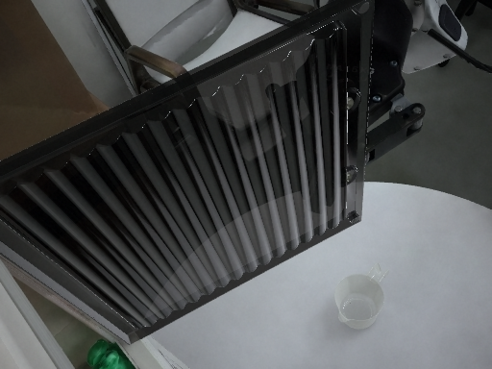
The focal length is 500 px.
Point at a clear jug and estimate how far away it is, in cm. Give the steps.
Pixel: (363, 309)
Edge pixels: (354, 328), (363, 273)
Size in the image = sqrt((363 - 354)^2 + (328 - 273)^2) = 56 px
Actual size: about 9.8 cm
Depth = focal length * actual size / size in the image = 500 * 9.8 / 56 = 87.5 cm
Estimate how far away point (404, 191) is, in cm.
102.6
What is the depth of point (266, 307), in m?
0.947
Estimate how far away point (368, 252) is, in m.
0.971
